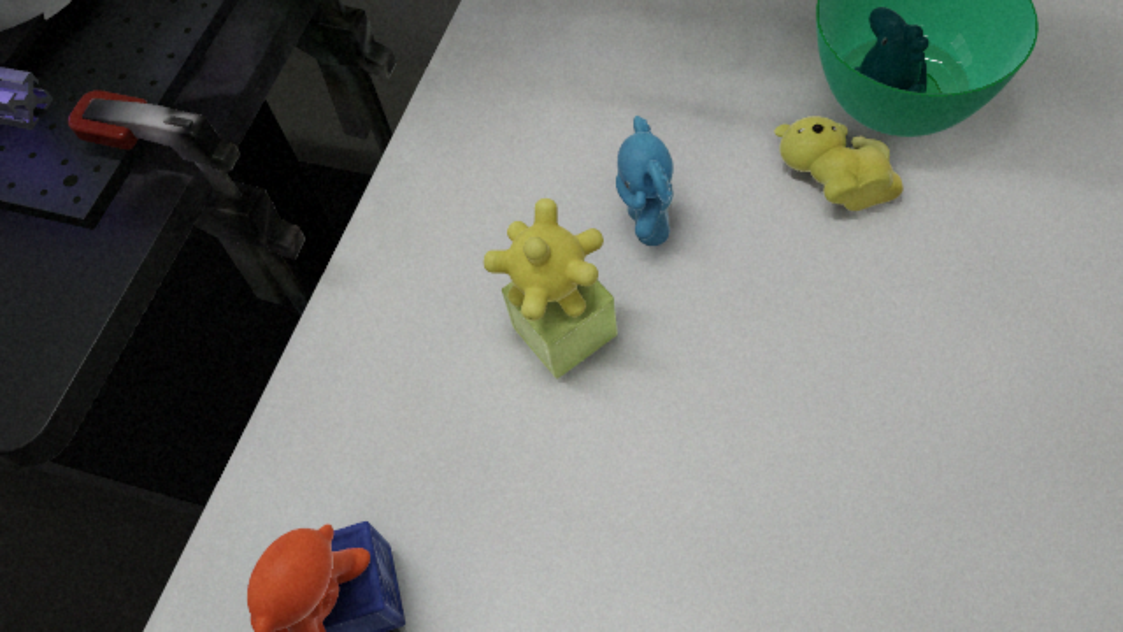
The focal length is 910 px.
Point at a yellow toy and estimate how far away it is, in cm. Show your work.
Position in the image: (846, 172)
Endpoints: (781, 139), (901, 191)
Size in pixels = √((901 - 781)² + (191 - 139)²) = 131 px
Physical size ≈ 9.5 cm
Depth = focal length · physical size / size in pixels = 910 · 9.5 / 131 = 66.0 cm
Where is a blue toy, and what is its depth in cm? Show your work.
Position in the image: (639, 183)
Endpoints: (644, 119), (644, 244)
Size in pixels = 244 - 119 = 125 px
Physical size ≈ 8.7 cm
Depth = focal length · physical size / size in pixels = 910 · 8.7 / 125 = 63.3 cm
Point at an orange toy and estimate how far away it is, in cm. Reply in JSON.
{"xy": [307, 574], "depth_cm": 44.6}
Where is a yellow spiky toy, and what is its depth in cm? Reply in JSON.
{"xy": [539, 248], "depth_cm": 53.1}
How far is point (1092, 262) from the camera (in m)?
0.632
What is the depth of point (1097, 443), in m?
0.571
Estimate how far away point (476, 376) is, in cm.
63.1
